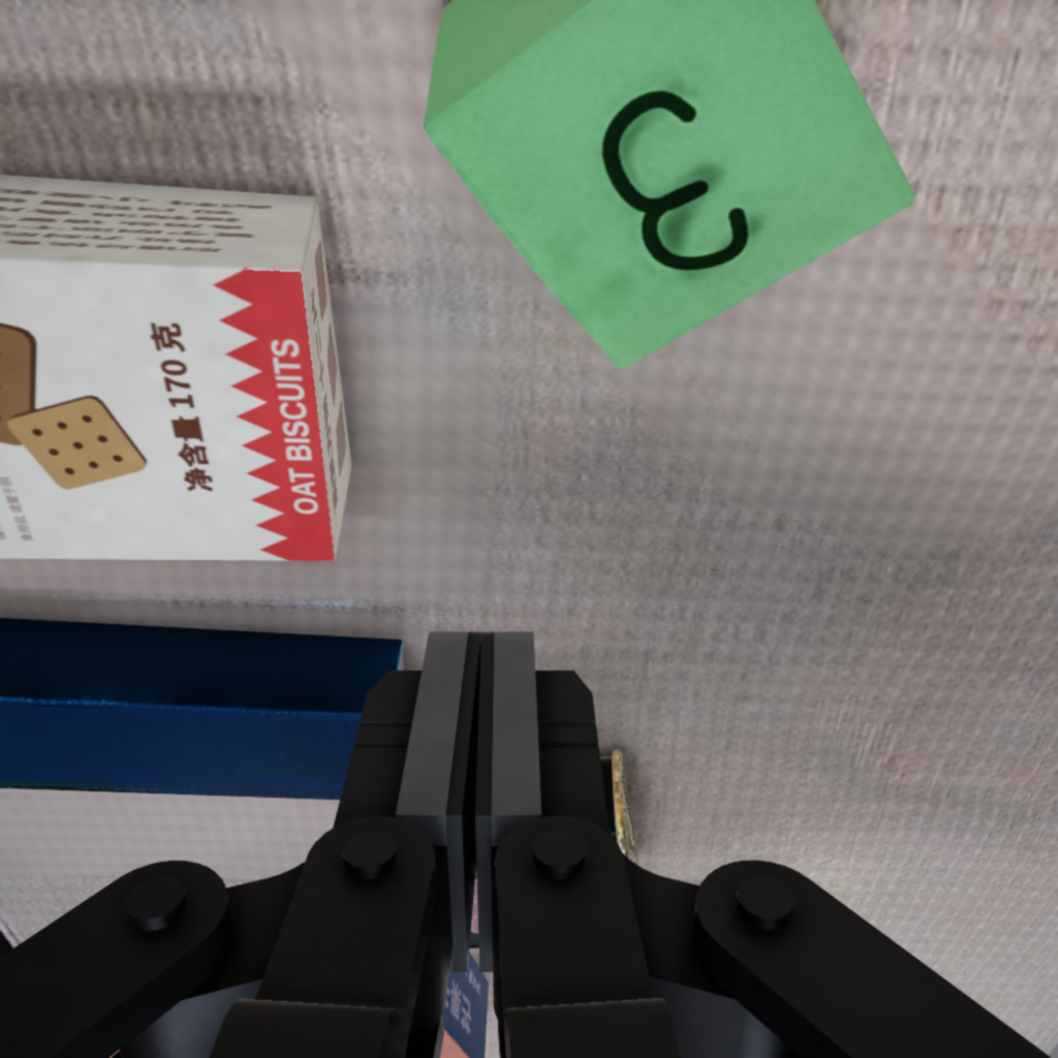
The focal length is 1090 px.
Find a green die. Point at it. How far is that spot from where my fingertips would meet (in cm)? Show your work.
Where the fingertips would meet: pixel (482, 720), depth ≈ 14.0 cm
Green die: pixel (746, 158), depth ≈ 20.5 cm
Ahead = object depth − fingertip depth = 20.5 − 14.0 = 6.5 cm
Right of the fingertips ≈ 4.7 cm
Down from the fingertips ≈ -9.4 cm
Total distance = √(ahead² + right² + down²) = √(6.5² + 4.7² + (-9.4)²) = 12.4 cm
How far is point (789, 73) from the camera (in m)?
0.194
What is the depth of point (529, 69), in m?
0.195
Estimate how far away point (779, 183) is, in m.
0.209
